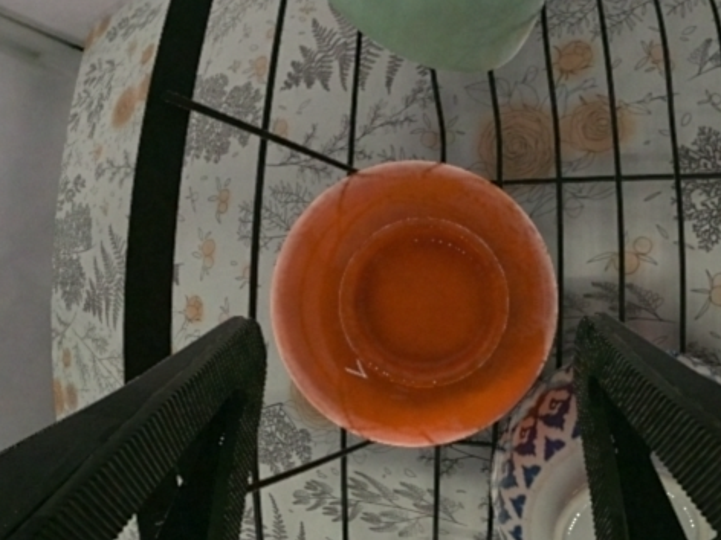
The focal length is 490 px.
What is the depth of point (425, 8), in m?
0.157
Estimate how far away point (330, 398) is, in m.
0.151
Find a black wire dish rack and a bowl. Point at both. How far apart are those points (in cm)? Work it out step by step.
Black wire dish rack: at (144, 264), depth ≈ 11.1 cm
Bowl: at (408, 264), depth ≈ 14.2 cm
Difference across the image ≈ 6.8 cm
Depth difference = 14.2 - 11.1 = 3.1 cm
Total distance = sqrt(difference across the image^2 + depth difference^2) = sqrt(6.8^2 + 3.1^2) = 7.5 cm
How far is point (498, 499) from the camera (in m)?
0.164
